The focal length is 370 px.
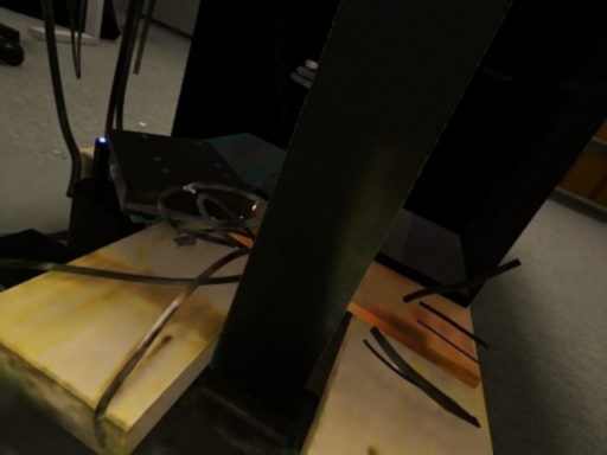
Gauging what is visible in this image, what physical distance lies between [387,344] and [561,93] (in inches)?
19.41

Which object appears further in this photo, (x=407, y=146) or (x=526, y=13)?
(x=526, y=13)

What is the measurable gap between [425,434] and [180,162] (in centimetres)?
34.2

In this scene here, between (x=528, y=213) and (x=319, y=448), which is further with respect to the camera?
(x=528, y=213)

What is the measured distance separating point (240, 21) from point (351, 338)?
1.655ft

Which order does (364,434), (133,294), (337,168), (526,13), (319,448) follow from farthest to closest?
(526,13) > (133,294) > (364,434) > (319,448) > (337,168)

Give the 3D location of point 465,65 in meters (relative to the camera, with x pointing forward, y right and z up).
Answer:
(0.181, 0.080, 0.080)

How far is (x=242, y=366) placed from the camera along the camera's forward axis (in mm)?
293

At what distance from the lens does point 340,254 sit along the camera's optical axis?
9.22 inches

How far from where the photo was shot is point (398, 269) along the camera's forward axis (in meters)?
0.502

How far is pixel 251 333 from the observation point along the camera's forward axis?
279 millimetres

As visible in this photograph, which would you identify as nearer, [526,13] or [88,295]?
[88,295]

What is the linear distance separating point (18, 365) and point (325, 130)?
0.774 feet

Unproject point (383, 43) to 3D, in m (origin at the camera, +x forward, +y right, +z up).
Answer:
(0.190, 0.041, 0.095)

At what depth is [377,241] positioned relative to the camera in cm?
22.3

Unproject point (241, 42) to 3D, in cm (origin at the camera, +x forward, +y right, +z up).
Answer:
(60.5, -10.2, 30.5)

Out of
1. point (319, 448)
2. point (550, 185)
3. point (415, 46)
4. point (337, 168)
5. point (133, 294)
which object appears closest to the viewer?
point (415, 46)

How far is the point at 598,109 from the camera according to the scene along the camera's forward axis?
399 mm

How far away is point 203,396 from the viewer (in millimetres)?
286

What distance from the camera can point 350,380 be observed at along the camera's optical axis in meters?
0.303

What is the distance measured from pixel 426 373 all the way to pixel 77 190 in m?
0.417

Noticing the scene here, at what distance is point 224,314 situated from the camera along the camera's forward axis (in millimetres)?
315

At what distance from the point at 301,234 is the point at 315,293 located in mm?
43
